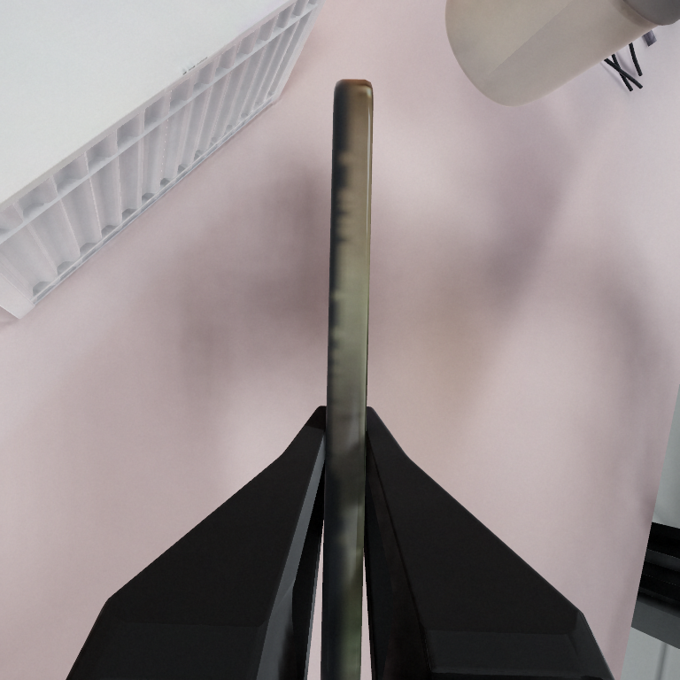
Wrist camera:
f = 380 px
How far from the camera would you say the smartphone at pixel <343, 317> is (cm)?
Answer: Close to 9.2 centimeters.
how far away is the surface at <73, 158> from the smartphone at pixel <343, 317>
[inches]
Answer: My estimate is 4.0 inches.
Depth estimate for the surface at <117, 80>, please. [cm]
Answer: It's roughly 12.6 centimeters from the lens.
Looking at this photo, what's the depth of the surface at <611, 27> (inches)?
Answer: Close to 5.3 inches.
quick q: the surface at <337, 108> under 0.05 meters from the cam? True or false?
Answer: false
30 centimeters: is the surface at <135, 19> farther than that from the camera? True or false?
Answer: false
